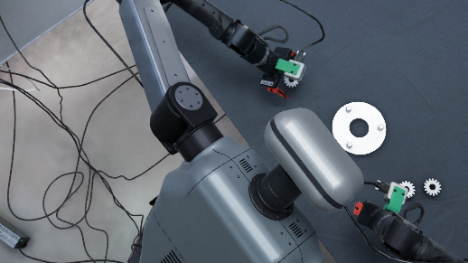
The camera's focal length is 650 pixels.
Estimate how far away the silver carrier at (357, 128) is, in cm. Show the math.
True span ≈ 13.6 cm
Opposite edges: (332, 128), (385, 128)
Apparent span = 385 − 332 = 53 px
Distance from the camera = focal length × true span / apparent span = 650 × 13.6 / 53 = 166.8 cm
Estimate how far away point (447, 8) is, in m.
1.760
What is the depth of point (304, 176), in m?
1.037
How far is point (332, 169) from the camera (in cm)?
102.8
